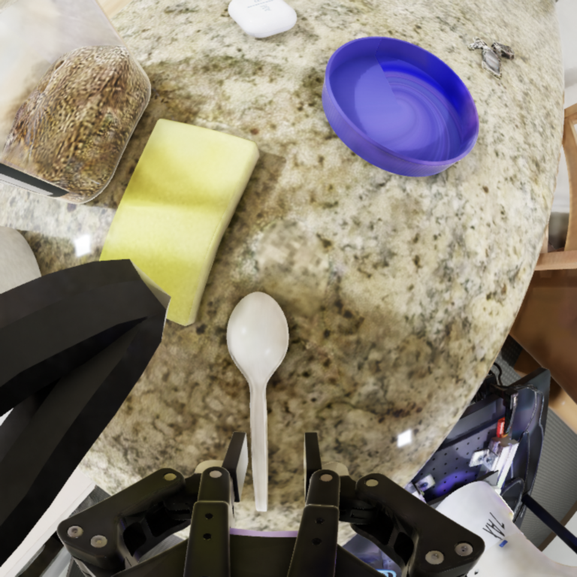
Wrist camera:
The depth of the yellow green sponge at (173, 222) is fifteen centimetres.
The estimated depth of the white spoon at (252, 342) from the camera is sixteen centimetres.
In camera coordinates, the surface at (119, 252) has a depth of fifteen centimetres.
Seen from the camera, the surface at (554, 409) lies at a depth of seventy-two centimetres.
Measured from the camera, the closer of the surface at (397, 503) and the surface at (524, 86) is the surface at (397, 503).
